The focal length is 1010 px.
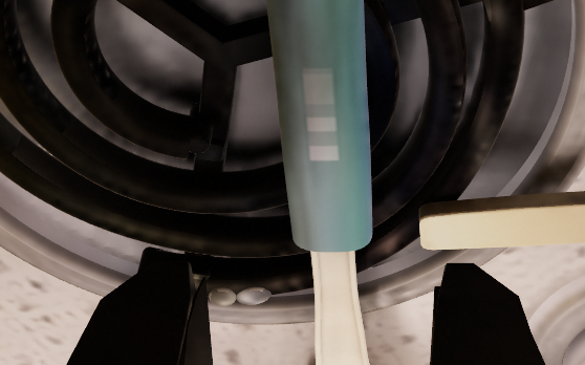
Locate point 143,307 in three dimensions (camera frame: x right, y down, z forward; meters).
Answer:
(-0.018, 0.016, 0.126)

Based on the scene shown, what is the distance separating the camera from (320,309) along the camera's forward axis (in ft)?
0.616

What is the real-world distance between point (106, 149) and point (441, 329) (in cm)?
8.1

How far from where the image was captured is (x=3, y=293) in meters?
0.227

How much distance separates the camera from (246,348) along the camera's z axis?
9.23 inches

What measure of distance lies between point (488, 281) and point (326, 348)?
3.18 inches

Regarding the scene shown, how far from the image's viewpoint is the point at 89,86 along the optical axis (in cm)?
16.6

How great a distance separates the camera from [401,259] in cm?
20.1

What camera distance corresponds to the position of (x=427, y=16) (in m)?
0.153

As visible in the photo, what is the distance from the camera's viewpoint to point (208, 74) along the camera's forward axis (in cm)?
17.0

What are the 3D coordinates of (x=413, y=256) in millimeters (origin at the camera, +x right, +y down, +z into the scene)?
(24, 15, 199)

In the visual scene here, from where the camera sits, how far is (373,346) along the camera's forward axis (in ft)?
0.758

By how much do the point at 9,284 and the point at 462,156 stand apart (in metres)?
0.109

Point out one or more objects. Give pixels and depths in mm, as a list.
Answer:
- teal-handled utensil (321, 104): 147 mm
